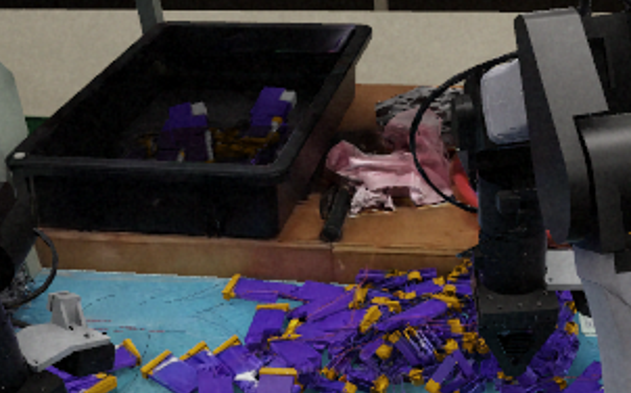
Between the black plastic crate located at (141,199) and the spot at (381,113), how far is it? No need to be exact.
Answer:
about 0.34 m
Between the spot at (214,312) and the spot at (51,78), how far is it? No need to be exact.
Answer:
about 0.79 m
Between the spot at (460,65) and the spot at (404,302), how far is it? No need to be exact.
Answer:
about 0.68 m
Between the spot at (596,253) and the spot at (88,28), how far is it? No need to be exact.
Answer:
about 1.56 m
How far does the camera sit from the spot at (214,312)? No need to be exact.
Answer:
about 1.02 m
